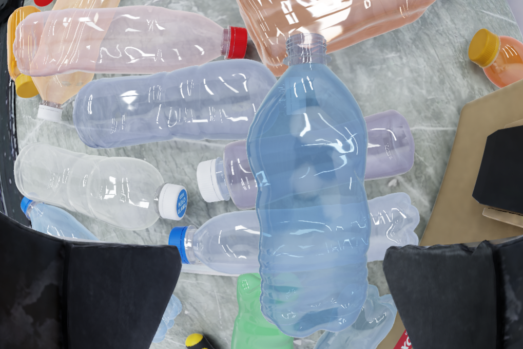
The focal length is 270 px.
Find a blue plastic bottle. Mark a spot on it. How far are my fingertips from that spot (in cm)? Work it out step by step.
Where the fingertips would meet: pixel (283, 246), depth ~ 9.9 cm
Blue plastic bottle: pixel (310, 234), depth ~ 16.2 cm
Ahead = object depth - fingertip depth = 16.2 - 9.9 = 6.3 cm
Right of the fingertips ~ 1.6 cm
Down from the fingertips ~ 1.7 cm
Distance = sqrt(ahead**2 + right**2 + down**2) = sqrt(6.3**2 + 1.6**2 + 1.7**2) = 6.7 cm
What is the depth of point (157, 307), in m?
0.077
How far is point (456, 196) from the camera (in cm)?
20.3
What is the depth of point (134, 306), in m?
0.063
